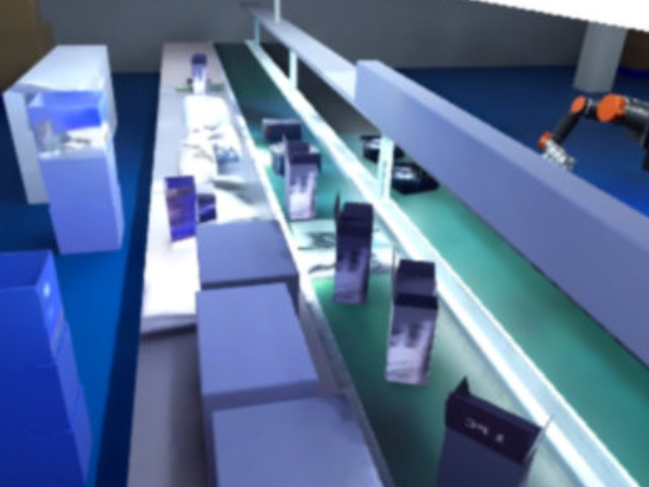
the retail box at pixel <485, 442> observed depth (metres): 1.08
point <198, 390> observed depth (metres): 1.56
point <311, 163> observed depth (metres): 2.48
